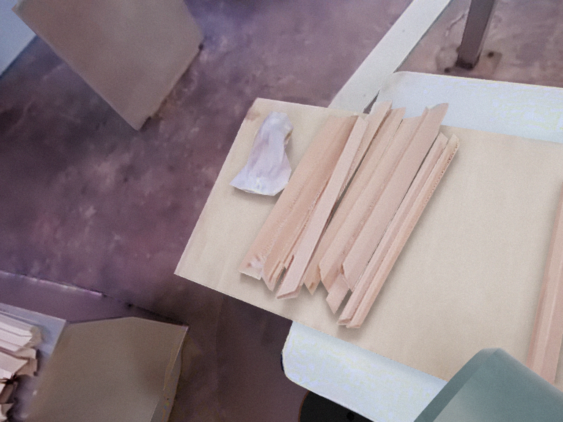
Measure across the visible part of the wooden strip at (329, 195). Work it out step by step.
True size ≈ 27.6 cm
Edges: (285, 298), (362, 119)
Size in pixels = √((362 - 285)² + (298 - 119)²) = 195 px
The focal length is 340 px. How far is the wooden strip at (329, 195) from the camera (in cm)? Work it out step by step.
Depth = focal length × true size / size in pixels = 340 × 27.6 / 195 = 48.1 cm
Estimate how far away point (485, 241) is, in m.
0.43
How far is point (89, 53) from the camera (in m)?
1.02
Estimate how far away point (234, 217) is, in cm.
53.2
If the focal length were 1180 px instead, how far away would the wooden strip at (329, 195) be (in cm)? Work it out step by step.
Depth = focal length × true size / size in pixels = 1180 × 27.6 / 195 = 167.0 cm
